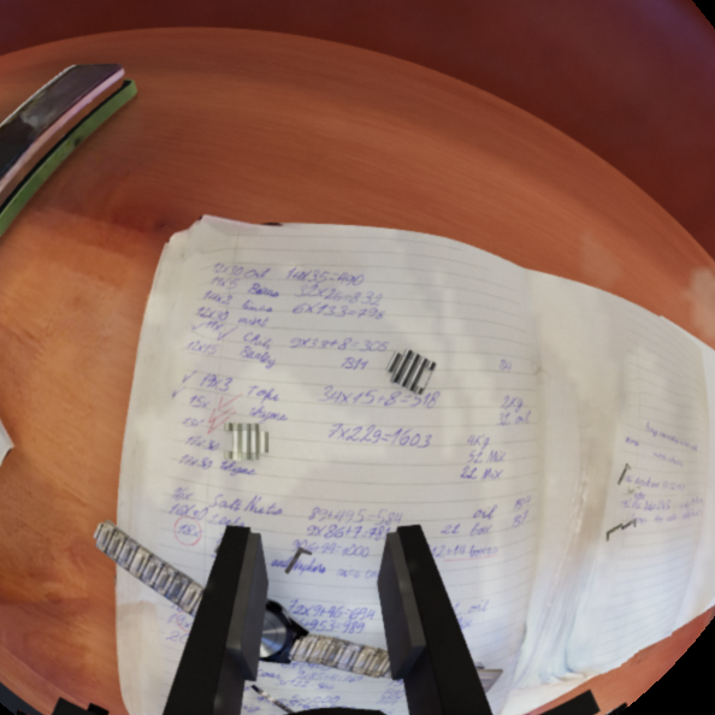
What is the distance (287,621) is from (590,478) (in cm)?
14.1

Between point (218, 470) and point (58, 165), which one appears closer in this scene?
point (218, 470)

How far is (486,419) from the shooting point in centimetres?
12.5

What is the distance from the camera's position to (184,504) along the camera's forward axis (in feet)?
0.351

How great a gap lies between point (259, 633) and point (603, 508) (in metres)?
0.155

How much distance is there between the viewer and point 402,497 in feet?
0.379

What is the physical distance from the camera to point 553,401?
142mm

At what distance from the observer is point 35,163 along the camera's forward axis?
11.9cm

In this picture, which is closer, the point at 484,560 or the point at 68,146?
the point at 484,560

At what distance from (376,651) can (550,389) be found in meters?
0.133

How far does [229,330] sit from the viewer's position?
0.414 ft

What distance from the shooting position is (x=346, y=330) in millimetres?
129

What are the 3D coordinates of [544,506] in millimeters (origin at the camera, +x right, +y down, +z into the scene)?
(86, 68, 130)

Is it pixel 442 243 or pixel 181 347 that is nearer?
pixel 181 347

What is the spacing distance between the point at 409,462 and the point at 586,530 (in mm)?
102

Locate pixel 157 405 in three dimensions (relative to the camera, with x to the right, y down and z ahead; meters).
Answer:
(-0.077, 0.020, 0.116)

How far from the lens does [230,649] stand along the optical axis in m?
0.049
